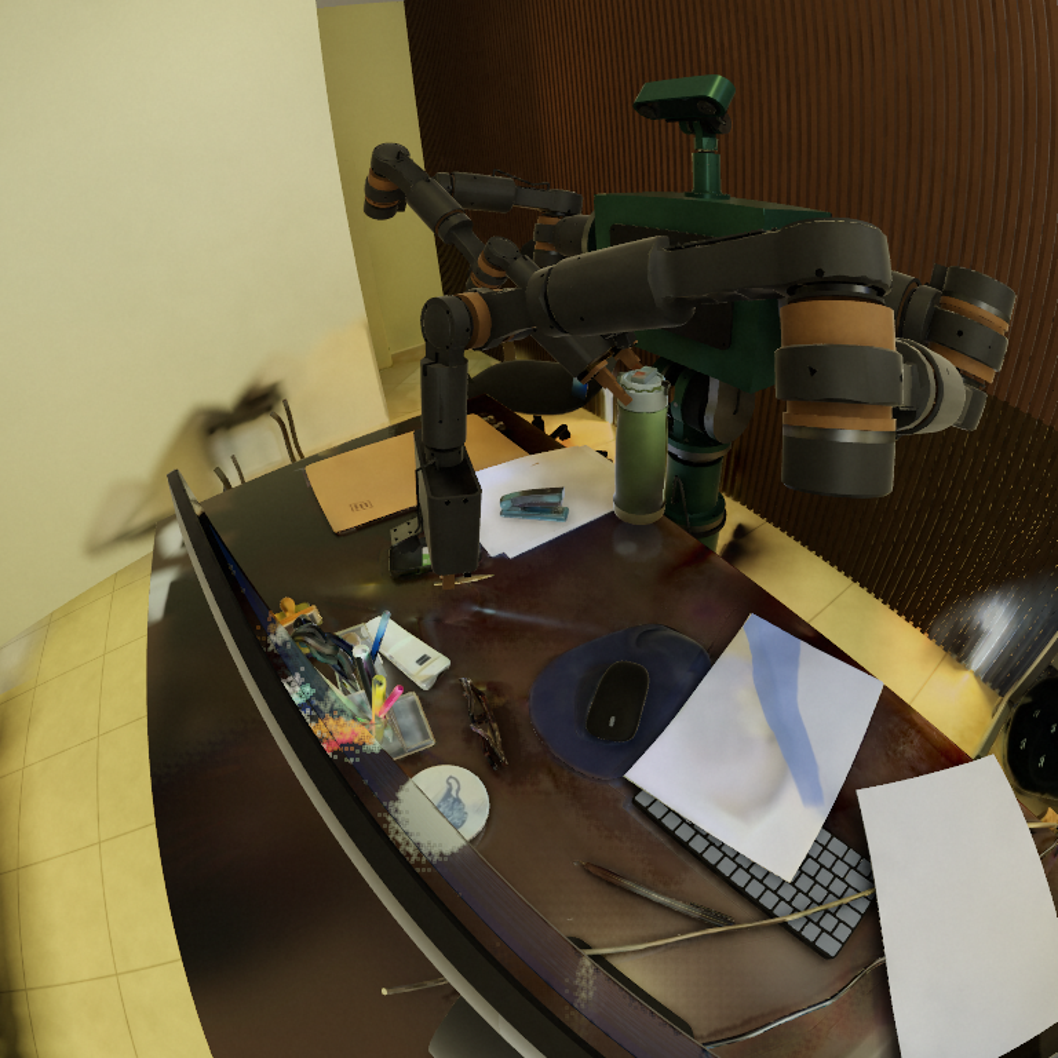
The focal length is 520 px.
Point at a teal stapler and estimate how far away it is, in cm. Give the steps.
Location: (521, 502)
Edge pixels: (500, 504), (561, 504)
Apparent size = 561 − 500 = 61 px
True size ≈ 10.4 cm
Distance = focal length × true size ÷ apparent size = 520 × 10.4 ÷ 61 = 88.7 cm
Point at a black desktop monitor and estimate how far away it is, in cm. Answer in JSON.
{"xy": [387, 838], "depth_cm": 7.4}
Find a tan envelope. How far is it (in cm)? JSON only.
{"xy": [372, 491], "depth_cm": 98.0}
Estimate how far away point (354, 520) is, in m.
0.912
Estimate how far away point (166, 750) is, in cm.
55.1
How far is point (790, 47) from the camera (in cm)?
93.5
